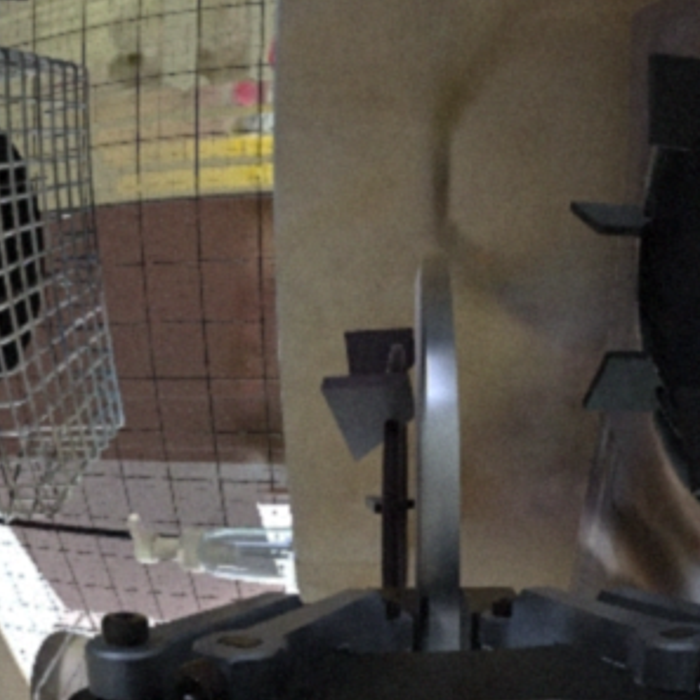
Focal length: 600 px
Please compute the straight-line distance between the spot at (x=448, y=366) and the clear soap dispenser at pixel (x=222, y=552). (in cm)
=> ~44.9 cm
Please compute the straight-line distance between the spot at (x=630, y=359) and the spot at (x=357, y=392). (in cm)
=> ~14.1 cm
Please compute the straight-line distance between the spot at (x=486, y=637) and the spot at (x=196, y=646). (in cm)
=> ~5.8 cm
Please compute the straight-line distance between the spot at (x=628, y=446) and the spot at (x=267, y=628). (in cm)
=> ~33.2 cm
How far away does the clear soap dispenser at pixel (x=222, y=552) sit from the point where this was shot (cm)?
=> ~53.3 cm
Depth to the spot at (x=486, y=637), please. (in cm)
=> ~9.5 cm
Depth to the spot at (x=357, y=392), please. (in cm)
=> ~17.7 cm
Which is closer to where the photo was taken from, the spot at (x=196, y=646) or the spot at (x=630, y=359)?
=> The spot at (x=196, y=646)
